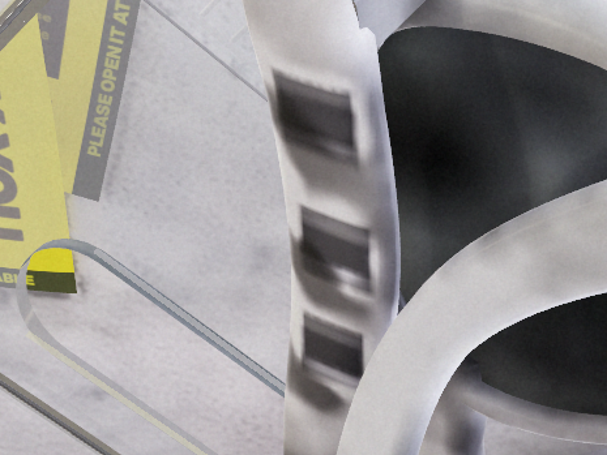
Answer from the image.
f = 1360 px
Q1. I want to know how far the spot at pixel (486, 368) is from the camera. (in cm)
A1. 12.4cm.

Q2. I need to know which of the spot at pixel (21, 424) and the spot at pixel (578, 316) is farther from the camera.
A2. The spot at pixel (21, 424).

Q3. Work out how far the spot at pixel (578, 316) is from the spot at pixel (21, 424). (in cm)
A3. 34.0cm.

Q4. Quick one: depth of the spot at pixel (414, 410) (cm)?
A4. 10.1cm.

